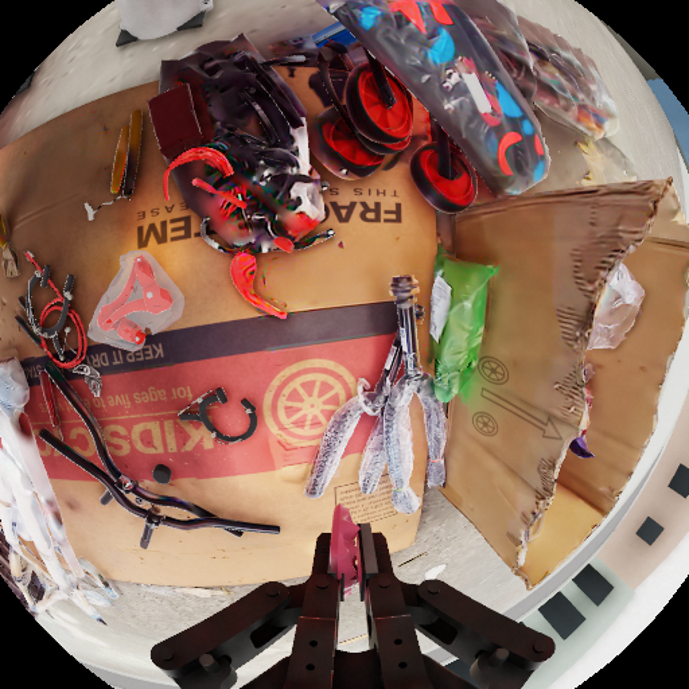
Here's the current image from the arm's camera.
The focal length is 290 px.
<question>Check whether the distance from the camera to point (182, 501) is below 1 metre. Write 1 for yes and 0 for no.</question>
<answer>1</answer>
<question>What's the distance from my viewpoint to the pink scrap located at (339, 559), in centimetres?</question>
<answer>I'd estimate 8.7 centimetres.</answer>
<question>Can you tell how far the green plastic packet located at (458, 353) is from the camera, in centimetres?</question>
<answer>That's 42.4 centimetres.</answer>
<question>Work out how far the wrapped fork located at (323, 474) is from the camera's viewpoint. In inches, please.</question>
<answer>Around 19.0 inches.</answer>
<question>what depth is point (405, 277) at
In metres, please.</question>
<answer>About 0.387 metres.</answer>
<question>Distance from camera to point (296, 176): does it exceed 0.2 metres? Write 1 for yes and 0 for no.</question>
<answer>1</answer>
